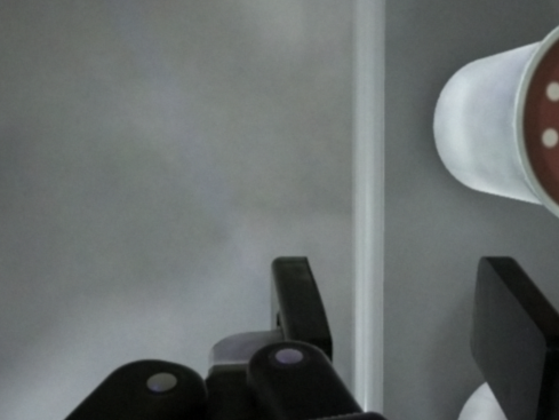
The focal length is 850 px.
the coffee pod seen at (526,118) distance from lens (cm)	18.2
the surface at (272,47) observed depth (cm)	21.2
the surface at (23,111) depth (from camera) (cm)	19.3
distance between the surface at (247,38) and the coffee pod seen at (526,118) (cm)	7.0
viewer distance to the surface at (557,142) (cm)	18.5
